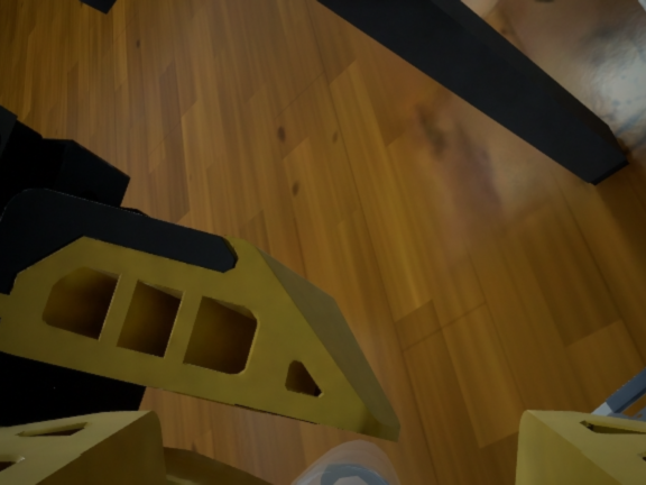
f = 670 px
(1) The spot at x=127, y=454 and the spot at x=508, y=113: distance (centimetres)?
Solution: Approximately 49.8 cm.
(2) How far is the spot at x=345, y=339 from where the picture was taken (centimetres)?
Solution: Approximately 11.9 cm.
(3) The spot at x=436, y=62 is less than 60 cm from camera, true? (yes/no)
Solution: Yes.
